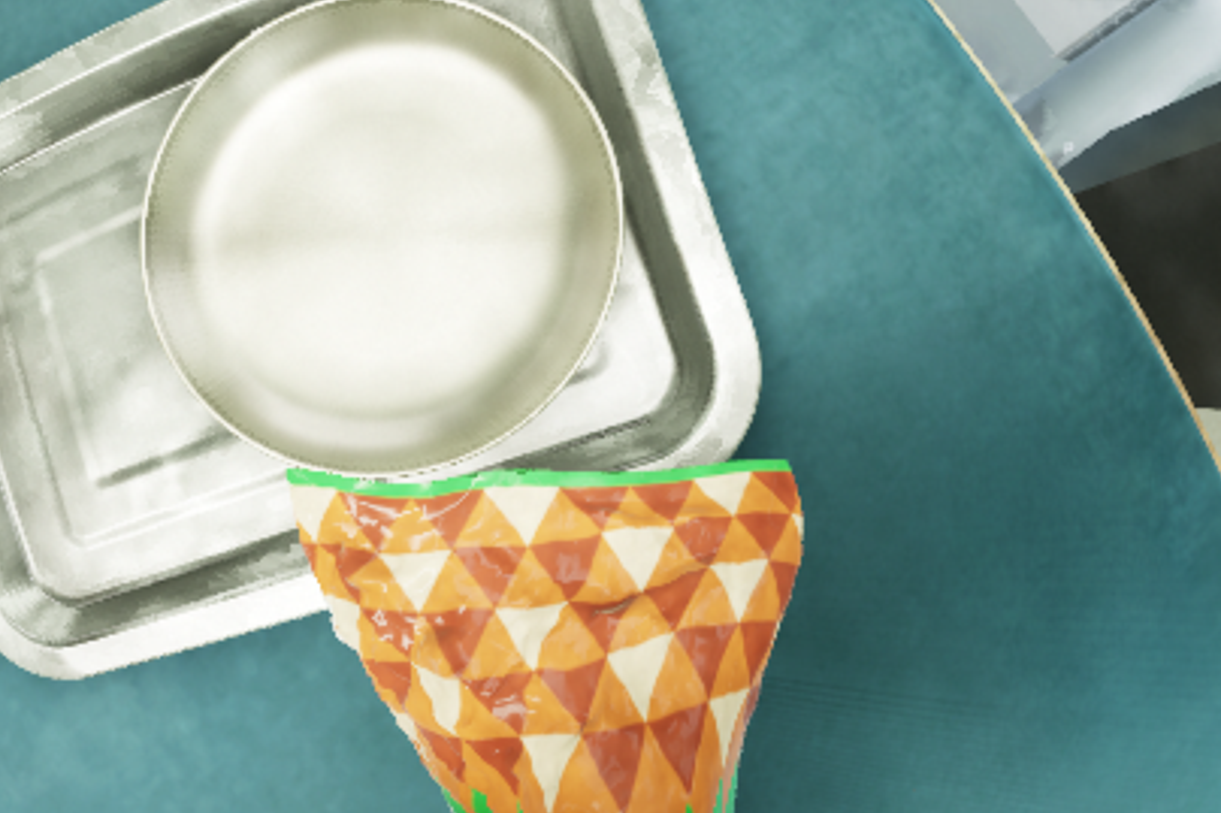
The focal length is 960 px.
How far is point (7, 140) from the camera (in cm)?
25.5
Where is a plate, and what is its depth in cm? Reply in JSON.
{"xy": [469, 197], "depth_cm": 26.2}
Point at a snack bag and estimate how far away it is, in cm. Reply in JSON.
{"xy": [584, 599], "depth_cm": 16.0}
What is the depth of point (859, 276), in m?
0.27
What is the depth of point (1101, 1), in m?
0.40
